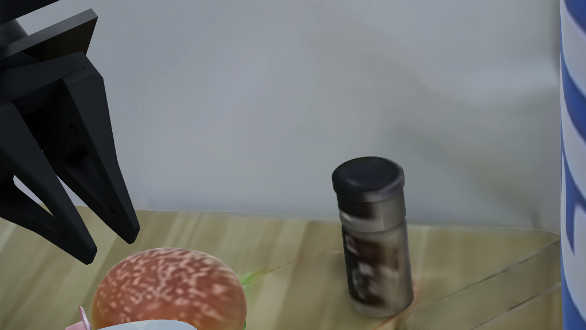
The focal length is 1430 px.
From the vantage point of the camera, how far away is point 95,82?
67.0 cm

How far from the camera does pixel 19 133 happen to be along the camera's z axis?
643 millimetres

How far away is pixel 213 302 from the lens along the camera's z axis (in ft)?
2.796

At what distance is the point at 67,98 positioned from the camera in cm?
66.7

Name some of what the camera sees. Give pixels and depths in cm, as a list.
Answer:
- black capped spice jar (372, 278): 92.8 cm

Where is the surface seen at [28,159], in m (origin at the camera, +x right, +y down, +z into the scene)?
(-0.119, -0.002, 0.642)

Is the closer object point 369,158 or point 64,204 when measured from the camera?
point 64,204

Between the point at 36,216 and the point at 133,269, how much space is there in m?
0.202

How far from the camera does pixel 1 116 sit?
0.640 m

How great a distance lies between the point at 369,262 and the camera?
3.025ft

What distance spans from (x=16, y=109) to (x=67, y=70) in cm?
3.6

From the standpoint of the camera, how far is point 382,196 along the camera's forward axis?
0.895 m

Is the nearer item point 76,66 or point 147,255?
point 76,66

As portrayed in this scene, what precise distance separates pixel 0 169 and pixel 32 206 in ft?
0.078

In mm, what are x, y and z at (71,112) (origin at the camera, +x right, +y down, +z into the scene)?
(-104, -25, 669)

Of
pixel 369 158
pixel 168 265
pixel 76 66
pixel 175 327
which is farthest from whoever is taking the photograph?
pixel 369 158

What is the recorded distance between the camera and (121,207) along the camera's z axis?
0.665m

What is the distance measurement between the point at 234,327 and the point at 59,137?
22.0cm
